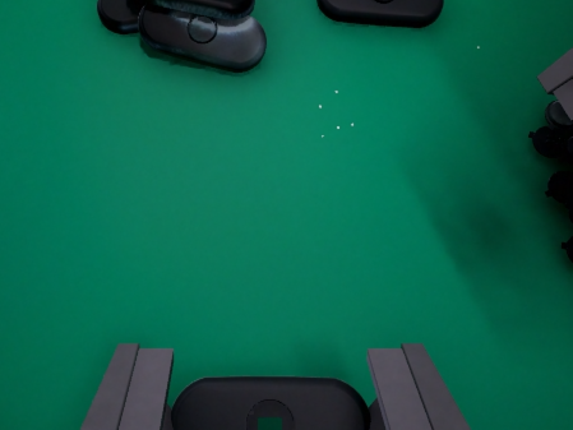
In the wrist camera view, aligning the jaws with the black oval cover @ (415, 5) takes a move of 55 millimetres right and 70 millimetres up.
